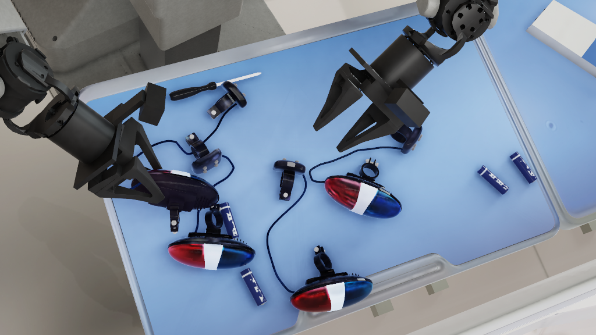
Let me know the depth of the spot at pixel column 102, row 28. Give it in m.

1.441

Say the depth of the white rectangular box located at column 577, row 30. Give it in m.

1.134

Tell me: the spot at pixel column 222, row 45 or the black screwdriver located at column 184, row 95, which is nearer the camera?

black screwdriver located at column 184, row 95

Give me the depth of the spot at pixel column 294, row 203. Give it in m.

0.989

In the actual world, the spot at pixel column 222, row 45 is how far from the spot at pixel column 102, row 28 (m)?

0.269

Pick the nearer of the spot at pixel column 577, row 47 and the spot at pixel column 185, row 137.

spot at pixel column 185, row 137

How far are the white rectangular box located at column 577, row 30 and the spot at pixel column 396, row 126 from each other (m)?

0.439

